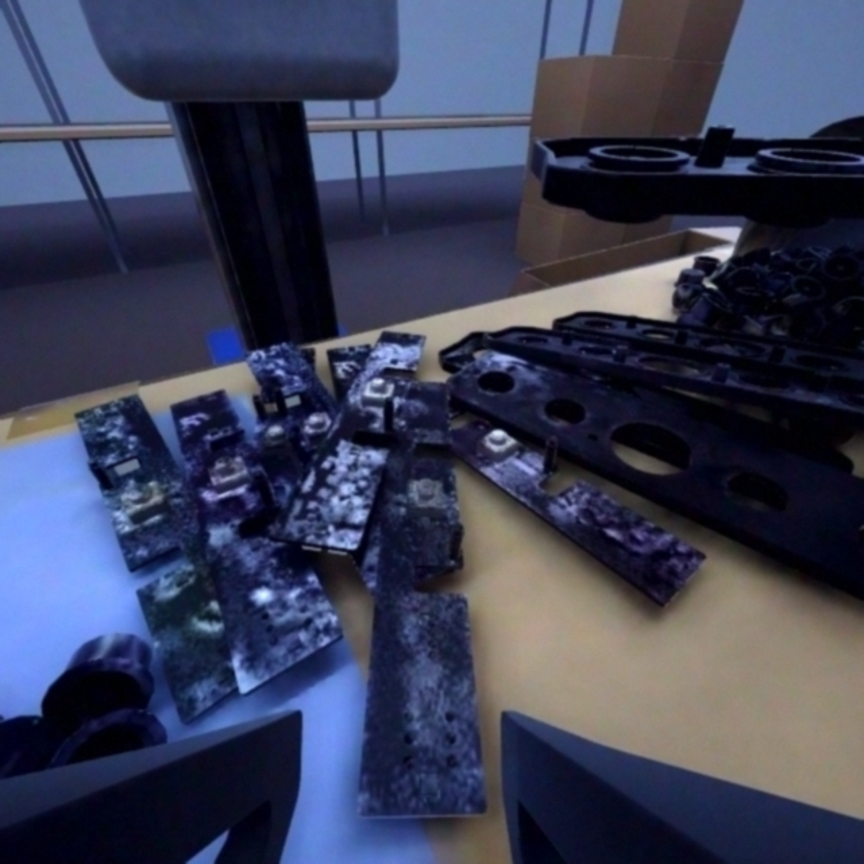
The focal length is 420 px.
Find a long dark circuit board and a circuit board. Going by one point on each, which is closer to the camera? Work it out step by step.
Long dark circuit board: at (411, 736), depth ≈ 8.8 cm
Circuit board: at (323, 493), depth ≈ 12.9 cm
Compare the depths: 8.8 < 12.9
Closer: long dark circuit board
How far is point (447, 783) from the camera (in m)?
0.08
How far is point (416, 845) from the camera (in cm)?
8.5
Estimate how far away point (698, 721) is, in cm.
10.2
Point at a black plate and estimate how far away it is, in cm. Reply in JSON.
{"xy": [722, 455], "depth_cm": 15.8}
